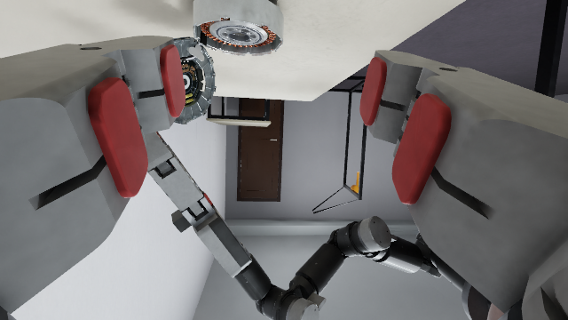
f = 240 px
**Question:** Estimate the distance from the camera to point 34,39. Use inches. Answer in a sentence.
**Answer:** The scene depth at point 34,39 is 14.3 inches.

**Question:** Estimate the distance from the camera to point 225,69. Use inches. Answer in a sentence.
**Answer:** The scene depth at point 225,69 is 19.3 inches.

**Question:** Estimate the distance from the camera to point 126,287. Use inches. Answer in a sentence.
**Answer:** The scene depth at point 126,287 is 45.2 inches.

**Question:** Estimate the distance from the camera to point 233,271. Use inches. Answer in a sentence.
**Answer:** The scene depth at point 233,271 is 15.1 inches.

